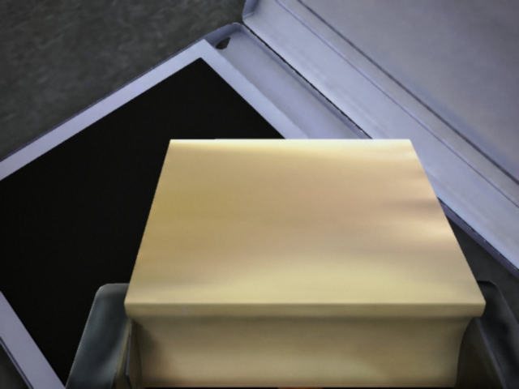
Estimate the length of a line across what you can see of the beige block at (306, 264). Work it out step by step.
True size ≈ 5.0 cm
Opposite edges: (134, 264), (467, 264)
Size in pixels = 467 - 134 = 333 px
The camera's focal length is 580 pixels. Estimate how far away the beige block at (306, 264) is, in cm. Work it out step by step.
Distance = focal length · true size / size in pixels = 580 · 5.0 / 333 = 8.7 cm
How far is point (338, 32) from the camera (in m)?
0.189
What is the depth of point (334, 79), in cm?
19.4
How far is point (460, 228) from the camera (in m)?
0.174
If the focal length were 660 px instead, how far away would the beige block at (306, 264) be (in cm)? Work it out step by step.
Distance = focal length · true size / size in pixels = 660 · 5.0 / 333 = 9.9 cm
